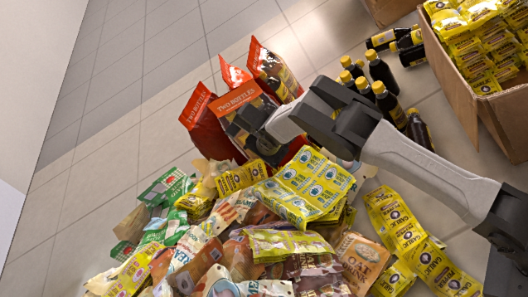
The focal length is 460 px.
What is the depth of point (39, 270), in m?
1.707
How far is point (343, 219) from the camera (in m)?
1.105
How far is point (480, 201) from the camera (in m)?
0.649
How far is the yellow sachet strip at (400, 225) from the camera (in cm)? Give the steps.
Physical span ≈ 9.2 cm
Endpoints: (381, 238), (414, 216)
Apparent span = √((414 − 381)² + (238 − 216)²) = 40 px
Depth = focal length × physical span ÷ apparent span = 460 × 9.2 ÷ 40 = 105.8 cm
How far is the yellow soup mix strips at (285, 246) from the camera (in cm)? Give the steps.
Physical span ≈ 17.6 cm
Endpoints: (250, 246), (330, 246)
Apparent span = 330 − 250 = 80 px
Depth = focal length × physical span ÷ apparent span = 460 × 17.6 ÷ 80 = 101.2 cm
